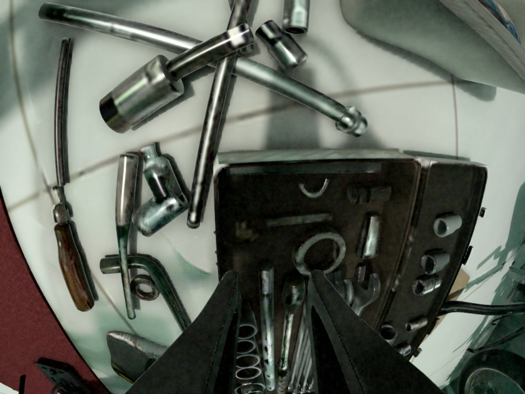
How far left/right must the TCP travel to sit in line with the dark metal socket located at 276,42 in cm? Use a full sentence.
The lateral move that lines the hand up with the dark metal socket located at 276,42 is 0.5 cm right.
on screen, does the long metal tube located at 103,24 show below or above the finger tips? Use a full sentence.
In the shot, the long metal tube located at 103,24 is above the finger tips.
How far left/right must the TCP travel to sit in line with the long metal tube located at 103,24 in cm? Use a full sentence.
The lateral move that lines the hand up with the long metal tube located at 103,24 is 11.7 cm left.
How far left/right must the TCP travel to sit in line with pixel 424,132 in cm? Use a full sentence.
The lateral move that lines the hand up with pixel 424,132 is 16.7 cm right.
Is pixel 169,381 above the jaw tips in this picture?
No.
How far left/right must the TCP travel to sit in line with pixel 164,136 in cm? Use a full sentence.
The lateral move that lines the hand up with pixel 164,136 is 7.8 cm left.
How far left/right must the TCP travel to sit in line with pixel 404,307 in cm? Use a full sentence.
The lateral move that lines the hand up with pixel 404,307 is 18.2 cm right.
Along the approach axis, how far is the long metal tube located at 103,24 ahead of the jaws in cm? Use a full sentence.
Along the tool axis, the long metal tube located at 103,24 sits beyond the tool tip by 9.9 cm.
